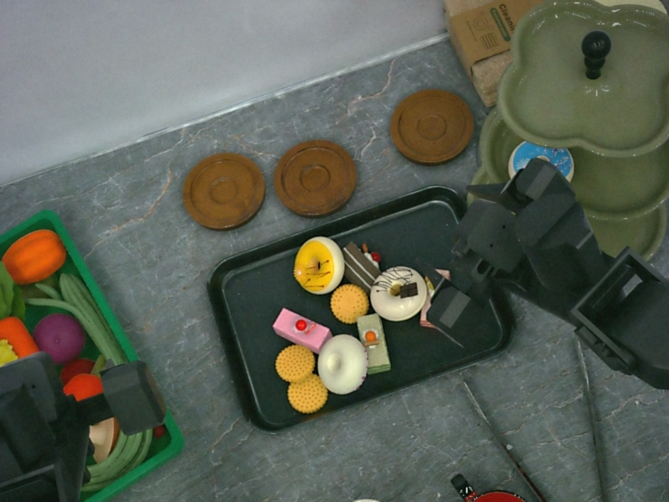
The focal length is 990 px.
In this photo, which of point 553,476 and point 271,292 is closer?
point 553,476

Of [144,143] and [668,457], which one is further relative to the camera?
[144,143]

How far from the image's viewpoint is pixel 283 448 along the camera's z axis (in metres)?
1.181

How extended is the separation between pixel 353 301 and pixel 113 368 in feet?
1.295

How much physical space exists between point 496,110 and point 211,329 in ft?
1.529

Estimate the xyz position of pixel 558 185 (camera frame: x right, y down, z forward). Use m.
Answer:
(0.210, -0.061, 0.925)

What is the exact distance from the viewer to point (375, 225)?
126.8 cm

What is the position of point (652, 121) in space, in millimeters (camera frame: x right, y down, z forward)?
(324, -132, 1004)

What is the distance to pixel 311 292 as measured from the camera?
4.084 feet

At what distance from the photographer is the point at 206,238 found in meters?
1.294

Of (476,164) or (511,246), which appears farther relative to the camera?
(476,164)

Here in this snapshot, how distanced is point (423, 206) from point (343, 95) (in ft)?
0.659

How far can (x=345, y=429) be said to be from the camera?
3.872 ft

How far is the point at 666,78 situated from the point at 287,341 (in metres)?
0.536

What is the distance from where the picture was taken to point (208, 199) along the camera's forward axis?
1304mm

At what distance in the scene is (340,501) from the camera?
115.0cm

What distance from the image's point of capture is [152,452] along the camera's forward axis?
119.6cm
